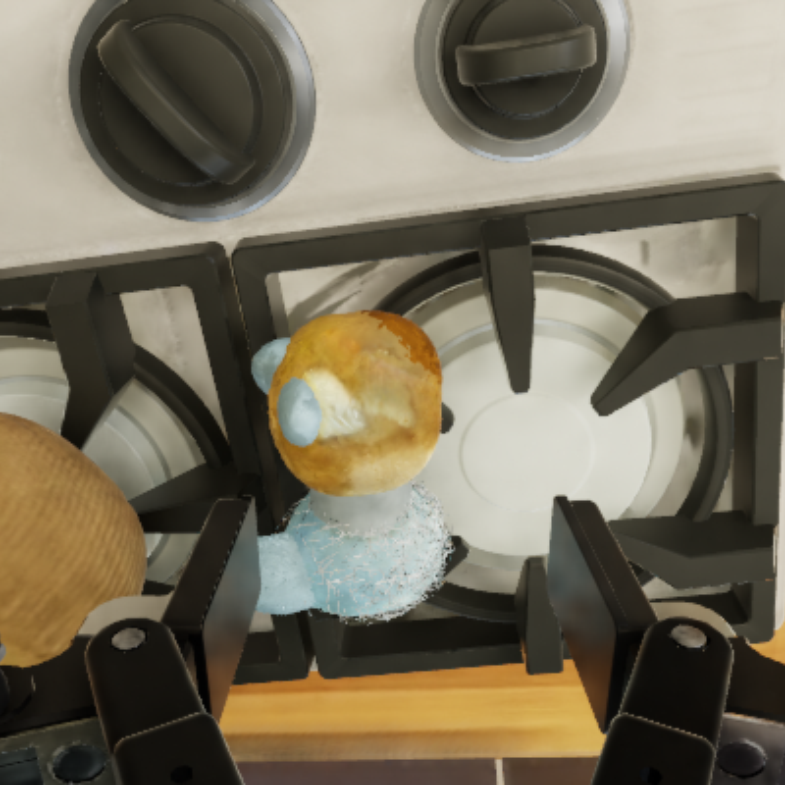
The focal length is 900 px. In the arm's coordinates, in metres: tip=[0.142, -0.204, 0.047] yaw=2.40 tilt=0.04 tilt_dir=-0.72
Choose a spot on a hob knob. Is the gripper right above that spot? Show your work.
Hob knob: pixel (161, 71)
Spot straight below the gripper: (413, 462)
Offset right in the picture ≈ -0.057 m
Offset up in the picture ≈ 0.079 m
Picture right, in the arm's axes = (cos(yaw), sin(yaw)) = (cos(2.40), sin(2.40)) = (-0.737, 0.675)
Picture up, in the arm's axes = (-sin(yaw), cos(yaw)) = (-0.675, -0.737)
Move = offset right × picture right + offset up × picture up = -0.057 × (-0.737, 0.675) + 0.079 × (-0.675, -0.737) = (-0.011, -0.097) m
Target = tip + move = (0.142, -0.204) + (-0.011, -0.097) = (0.131, -0.301) m
Length of the move = √((-0.011)² + (-0.097)²) = 0.098 m
Lined up (within 0.02 m)? 0.098 ≥ 0.02, so no
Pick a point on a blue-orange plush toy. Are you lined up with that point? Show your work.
Blue-orange plush toy: pixel (340, 556)
Spot straight below the gripper: (413, 462)
Offset right in the picture ≈ -0.017 m
Offset up in the picture ≈ -0.025 m
Picture right, in the arm's axes = (cos(yaw), sin(yaw)) = (cos(2.40), sin(2.40)) = (-0.737, 0.675)
Picture up, in the arm's axes = (-sin(yaw), cos(yaw)) = (-0.675, -0.737)
Move = offset right × picture right + offset up × picture up = -0.017 × (-0.737, 0.675) + (-0.025) × (-0.675, -0.737) = (0.029, 0.007) m
Target = tip + move = (0.142, -0.204) + (0.029, 0.007) = (0.171, -0.197) m
Length of the move = √(0.029² + 0.007²) = 0.030 m
Lined up (within 0.02 m)? 0.030 ≥ 0.02, so no
